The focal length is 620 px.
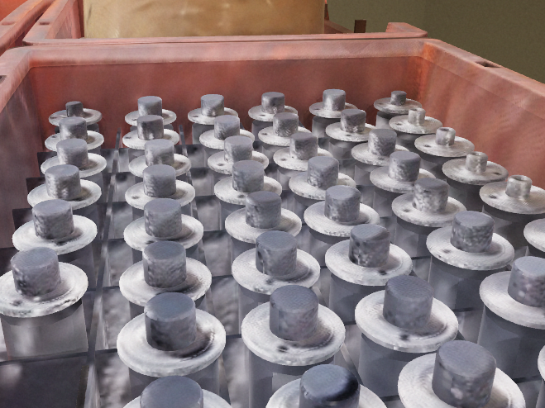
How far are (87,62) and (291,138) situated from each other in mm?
159

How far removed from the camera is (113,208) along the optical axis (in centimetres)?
31.2

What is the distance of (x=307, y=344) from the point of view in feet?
0.618

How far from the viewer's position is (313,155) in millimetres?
335

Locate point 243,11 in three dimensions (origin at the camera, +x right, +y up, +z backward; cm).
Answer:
(-2.2, 14.6, -47.2)

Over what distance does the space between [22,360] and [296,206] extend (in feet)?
0.488

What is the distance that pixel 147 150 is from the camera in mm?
318

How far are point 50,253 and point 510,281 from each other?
6.14 inches

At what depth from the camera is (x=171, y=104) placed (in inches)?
16.75

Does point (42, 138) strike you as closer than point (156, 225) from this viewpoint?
No

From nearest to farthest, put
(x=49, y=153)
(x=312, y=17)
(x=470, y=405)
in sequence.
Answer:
1. (x=470, y=405)
2. (x=49, y=153)
3. (x=312, y=17)

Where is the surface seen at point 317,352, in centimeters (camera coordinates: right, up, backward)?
(1.3, -4.4, -18.5)

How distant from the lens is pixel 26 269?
7.94 inches

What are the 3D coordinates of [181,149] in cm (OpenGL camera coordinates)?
(-5.7, 3.5, -39.0)

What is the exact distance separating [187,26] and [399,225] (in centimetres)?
26.5

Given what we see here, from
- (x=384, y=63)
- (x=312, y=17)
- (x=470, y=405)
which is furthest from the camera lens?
(x=312, y=17)

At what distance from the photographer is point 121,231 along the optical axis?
318 mm

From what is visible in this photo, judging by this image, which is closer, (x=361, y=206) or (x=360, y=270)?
(x=360, y=270)

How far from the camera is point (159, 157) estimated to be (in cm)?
31.8

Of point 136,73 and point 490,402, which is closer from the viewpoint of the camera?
point 490,402

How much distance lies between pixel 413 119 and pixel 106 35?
26.0 centimetres

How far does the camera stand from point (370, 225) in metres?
0.239

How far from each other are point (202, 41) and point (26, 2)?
0.889 ft
